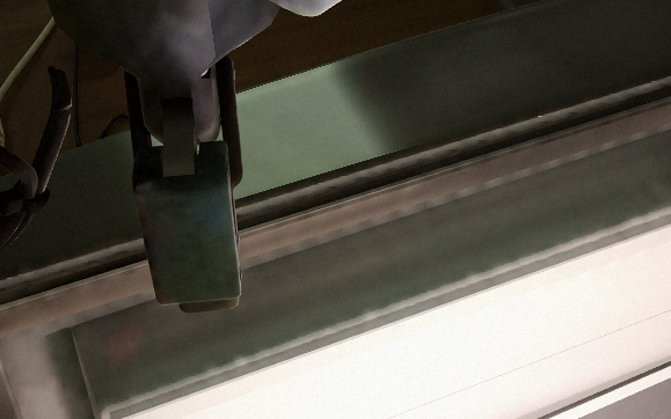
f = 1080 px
Operator: please estimate depth for point 203,124
[A] 16.7 cm
[B] 65.1 cm
[C] 8.5 cm
[D] 33.0 cm
Robot: [D]
Operator: Between point 357,398 and point 4,31, which is further from where the shot was taken?
[A] point 4,31
[B] point 357,398
Robot: [A]
Operator: What's the z-distance of point 323,127 from the camera?
[A] 51.6 cm
[B] 26.2 cm
Robot: [A]
Operator: What's the camera depth reading for point 406,160?
[A] 25.8 cm
[B] 50.7 cm
[C] 195.9 cm
[D] 99.7 cm
Robot: [B]
Operator: distance from camera to point 352,286?
[A] 50.7 cm
[B] 93.0 cm
Robot: [A]
Operator: 30 cm — is point 354,282 closer than that to the camera?
[A] No
[B] Yes
Robot: [A]
